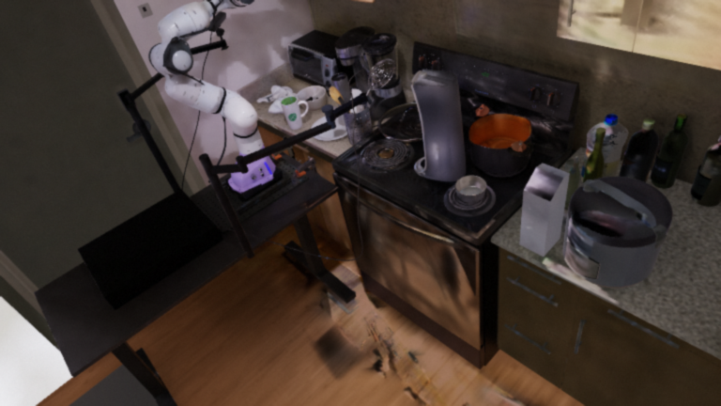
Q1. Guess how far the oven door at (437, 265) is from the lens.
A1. Maybe 6.4 ft.

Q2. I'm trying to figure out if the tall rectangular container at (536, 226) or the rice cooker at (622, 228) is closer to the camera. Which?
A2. The rice cooker is closer.

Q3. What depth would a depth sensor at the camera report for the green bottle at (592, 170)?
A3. It's about 5.4 ft away.

